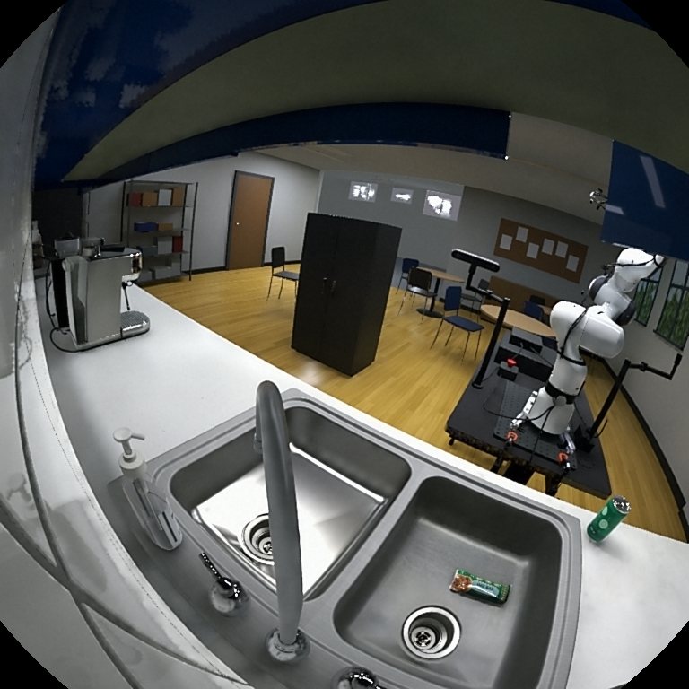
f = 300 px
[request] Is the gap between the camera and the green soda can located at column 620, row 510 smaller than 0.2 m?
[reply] Nope
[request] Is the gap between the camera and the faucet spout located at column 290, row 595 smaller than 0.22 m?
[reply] Yep
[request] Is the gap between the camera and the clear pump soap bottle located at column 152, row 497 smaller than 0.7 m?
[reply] Yep
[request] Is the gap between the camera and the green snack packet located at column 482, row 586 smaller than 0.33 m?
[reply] Nope
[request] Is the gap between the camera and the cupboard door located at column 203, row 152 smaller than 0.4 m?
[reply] Nope
